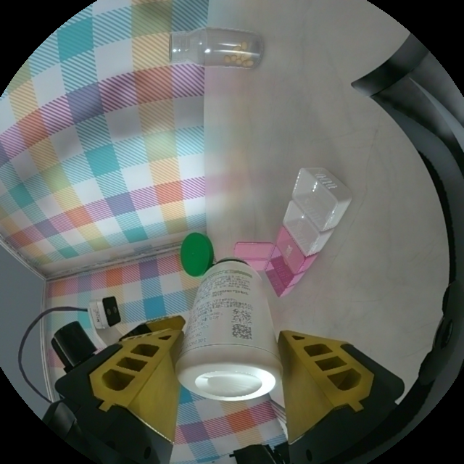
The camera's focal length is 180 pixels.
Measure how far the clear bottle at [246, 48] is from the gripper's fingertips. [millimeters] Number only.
245
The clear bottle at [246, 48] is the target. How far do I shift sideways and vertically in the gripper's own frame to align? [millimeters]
right 16, then up 225
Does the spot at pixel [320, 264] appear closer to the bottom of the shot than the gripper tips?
no
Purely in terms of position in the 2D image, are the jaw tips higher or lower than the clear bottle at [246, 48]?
lower
